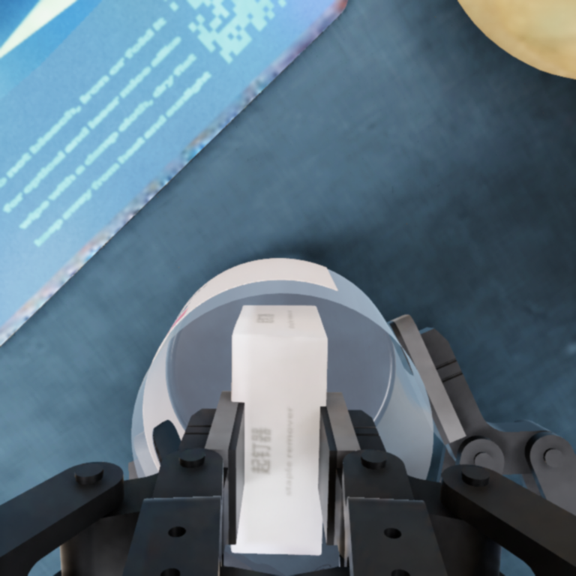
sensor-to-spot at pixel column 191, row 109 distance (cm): 18.7
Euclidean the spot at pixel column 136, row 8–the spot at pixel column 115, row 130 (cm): 3.8
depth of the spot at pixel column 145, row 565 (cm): 7.4
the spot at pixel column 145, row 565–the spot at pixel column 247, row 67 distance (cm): 15.5
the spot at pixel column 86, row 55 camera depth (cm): 18.4
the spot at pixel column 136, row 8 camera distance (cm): 18.1
